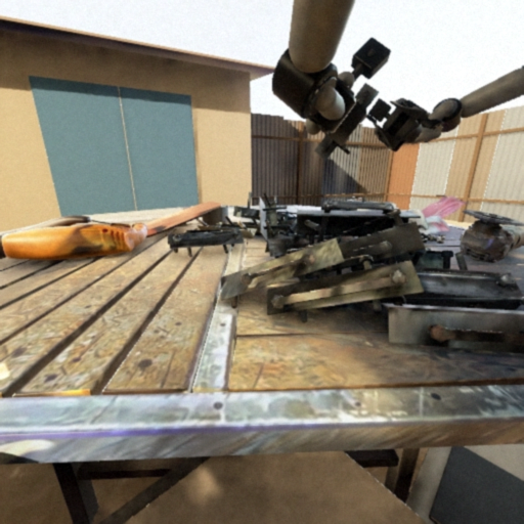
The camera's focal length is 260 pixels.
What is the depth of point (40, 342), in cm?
24.2
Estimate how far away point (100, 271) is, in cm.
42.6
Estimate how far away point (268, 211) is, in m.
0.700
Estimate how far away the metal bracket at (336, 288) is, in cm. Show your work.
Actual size ≈ 14.9 cm
Edges: (267, 300), (417, 275)
Size in pixels = √((417 - 267)² + (300 - 275)²) = 152 px
Depth = focal length · actual size / size in pixels = 260 · 14.9 / 152 = 25.5 cm
